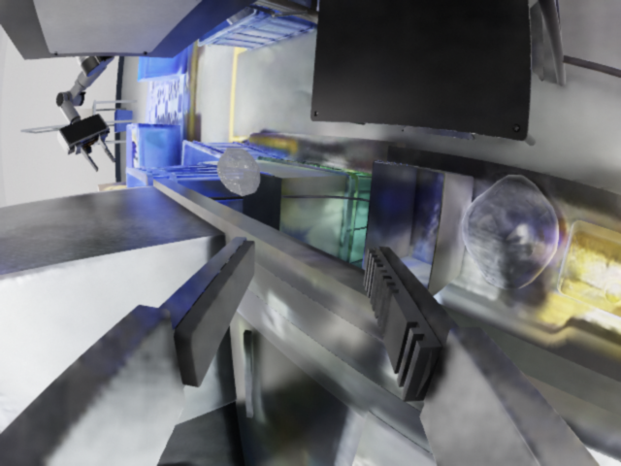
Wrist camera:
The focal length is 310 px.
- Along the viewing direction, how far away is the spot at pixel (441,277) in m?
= 0.613
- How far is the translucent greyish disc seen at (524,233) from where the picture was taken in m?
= 0.463
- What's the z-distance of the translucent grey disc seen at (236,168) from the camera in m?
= 0.428
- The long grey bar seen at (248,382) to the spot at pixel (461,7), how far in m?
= 0.629
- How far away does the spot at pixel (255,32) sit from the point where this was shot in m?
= 1.147
